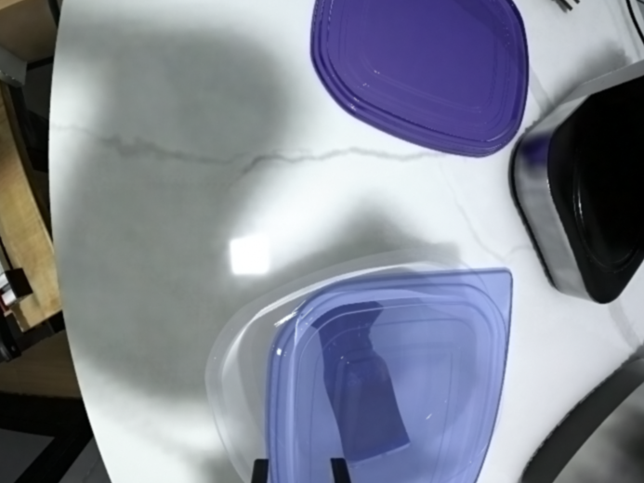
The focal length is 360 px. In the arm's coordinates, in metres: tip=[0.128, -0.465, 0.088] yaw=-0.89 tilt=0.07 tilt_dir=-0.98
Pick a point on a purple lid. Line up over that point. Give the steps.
Purple lid: at (372, 41)
Spot straight below the gripper: (296, 453)
Gap right in the image ≈ 0.057 m
Gap up in the image ≈ 0.224 m
Image right, in the arm's axes = (cos(yaw), sin(yaw)) = (cos(-0.89), sin(-0.89)) = (0.629, -0.777)
Image up, in the arm's axes = (-sin(yaw), cos(yaw)) = (0.777, 0.629)
Move = gap right * image right + gap up * image up = 0.057 * (0.629, -0.777) + 0.224 * (0.777, 0.629) = (0.210, 0.097) m
Goal = tip + move = (0.128, -0.465) + (0.210, 0.097) = (0.338, -0.368) m
Distance to move = sqrt(0.210^2 + 0.097^2) = 0.231 m
Lined up before moving (within 0.02 m)? 0.231 >= 0.02, so no
